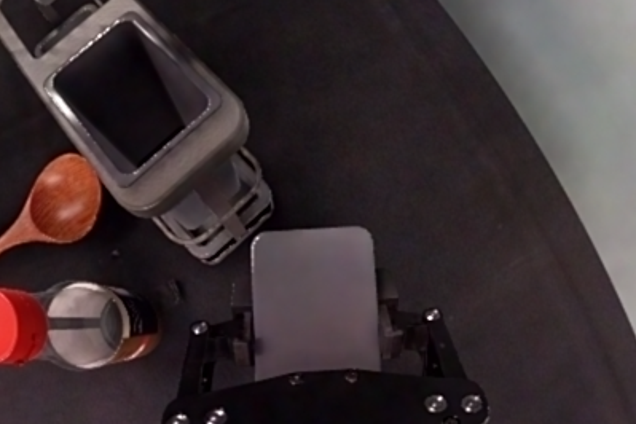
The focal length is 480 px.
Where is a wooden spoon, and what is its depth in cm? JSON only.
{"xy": [74, 209], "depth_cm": 33.1}
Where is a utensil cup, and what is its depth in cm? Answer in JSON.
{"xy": [131, 80], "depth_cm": 22.6}
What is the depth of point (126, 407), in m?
0.29
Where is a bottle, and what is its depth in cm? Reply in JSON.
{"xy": [104, 329], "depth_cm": 20.7}
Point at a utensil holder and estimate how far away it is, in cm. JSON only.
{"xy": [172, 168], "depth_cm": 17.0}
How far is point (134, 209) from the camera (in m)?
0.17
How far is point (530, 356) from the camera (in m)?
0.28
